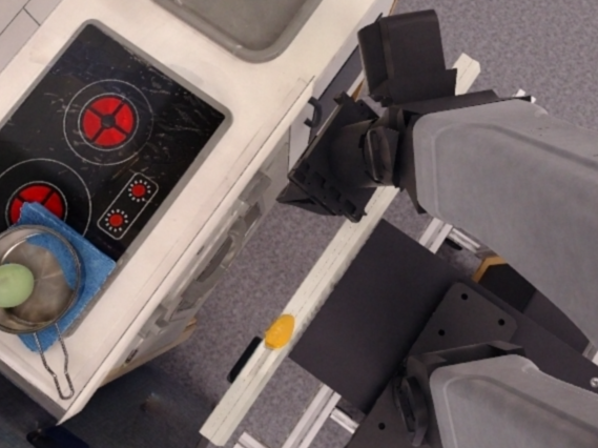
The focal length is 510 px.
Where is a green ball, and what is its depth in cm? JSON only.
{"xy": [4, 290], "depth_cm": 44.9}
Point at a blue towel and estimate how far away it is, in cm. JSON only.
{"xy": [97, 273], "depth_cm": 49.1}
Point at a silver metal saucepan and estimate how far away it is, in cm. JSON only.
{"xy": [43, 301], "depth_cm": 48.8}
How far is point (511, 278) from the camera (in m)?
0.90
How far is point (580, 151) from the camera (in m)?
0.18
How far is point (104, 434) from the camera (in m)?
0.68
